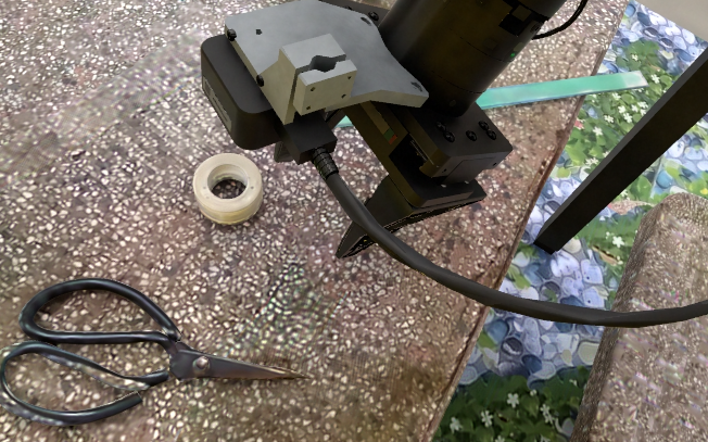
### Which lies at the greater depth: the teal green strip located at (x=620, y=80) or the tape roll located at (x=216, y=209)?
1. the tape roll 2. the teal green strip
2. the teal green strip

### Which is farther away in this picture, the surface at (x=507, y=92) or the black scissors located at (x=190, y=369)?
1. the surface at (x=507, y=92) 2. the black scissors located at (x=190, y=369)
1. the surface at (x=507, y=92)

### Identify the one closer to the camera: the surface at (x=416, y=96) or the surface at (x=303, y=59).
1. the surface at (x=416, y=96) 2. the surface at (x=303, y=59)
2. the surface at (x=303, y=59)

### Can you tell how far the surface at (x=639, y=313) is from the camera?
1. 191mm 2. 299mm
1. 191mm

### What's the depth of the surface at (x=266, y=37) in this frame?
1. 153mm 2. 436mm 3. 307mm 4. 217mm
4. 217mm

### Is the surface at (x=220, y=76) more distant from the camera than 150mm?
1. No 2. Yes
2. Yes

